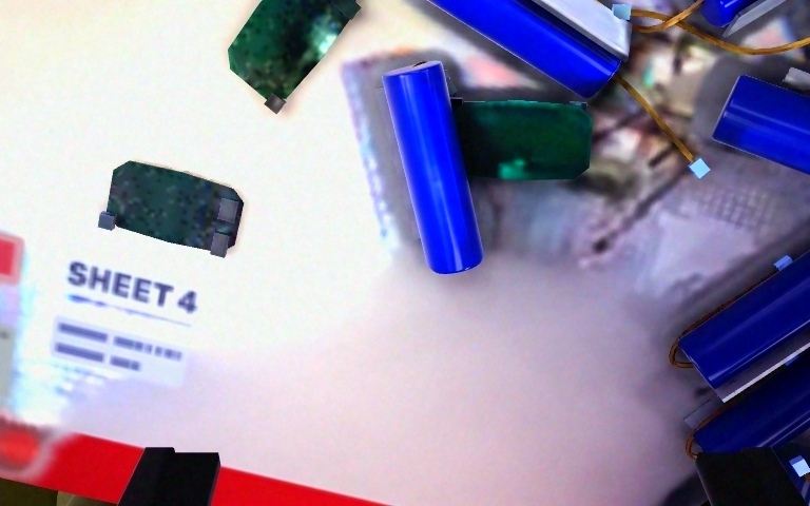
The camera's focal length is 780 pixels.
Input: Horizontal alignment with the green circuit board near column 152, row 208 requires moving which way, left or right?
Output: Left
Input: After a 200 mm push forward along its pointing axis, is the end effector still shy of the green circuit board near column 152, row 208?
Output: No
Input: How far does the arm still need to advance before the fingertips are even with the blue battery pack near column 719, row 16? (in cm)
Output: 12.0 cm
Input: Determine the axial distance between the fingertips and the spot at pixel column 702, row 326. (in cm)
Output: 10.2 cm
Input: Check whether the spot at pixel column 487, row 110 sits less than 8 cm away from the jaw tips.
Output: No
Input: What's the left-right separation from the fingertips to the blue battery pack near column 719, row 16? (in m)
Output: 0.081 m to the right
